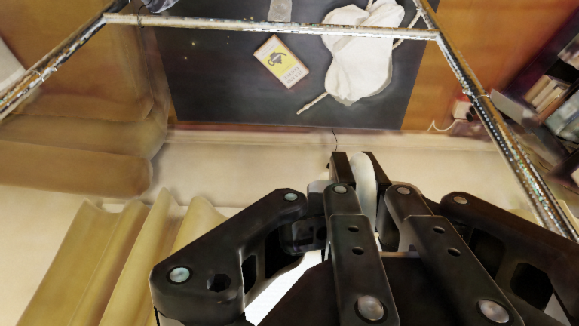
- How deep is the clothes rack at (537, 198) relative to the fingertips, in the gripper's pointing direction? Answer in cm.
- The forward offset of the clothes rack at (537, 198) from the gripper's fingertips along the gripper's axis is 17.6 centimetres.
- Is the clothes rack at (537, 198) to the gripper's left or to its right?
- With the gripper as reference, the clothes rack at (537, 198) sits to the right.
